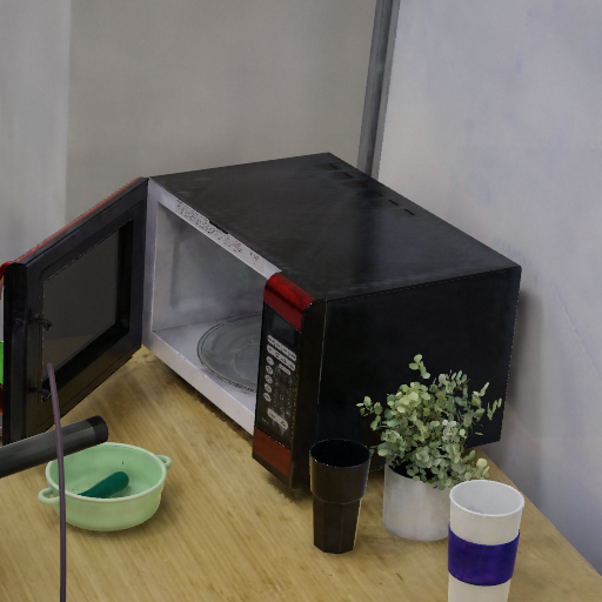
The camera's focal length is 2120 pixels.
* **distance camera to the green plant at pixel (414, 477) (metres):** 2.67
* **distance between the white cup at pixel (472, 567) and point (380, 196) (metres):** 0.72
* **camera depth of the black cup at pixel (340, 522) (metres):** 2.66
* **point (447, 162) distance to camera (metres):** 3.09
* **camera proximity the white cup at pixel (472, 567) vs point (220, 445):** white cup at pixel (472, 567)
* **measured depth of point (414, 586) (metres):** 2.62
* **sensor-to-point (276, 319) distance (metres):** 2.74
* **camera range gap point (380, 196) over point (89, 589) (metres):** 0.47
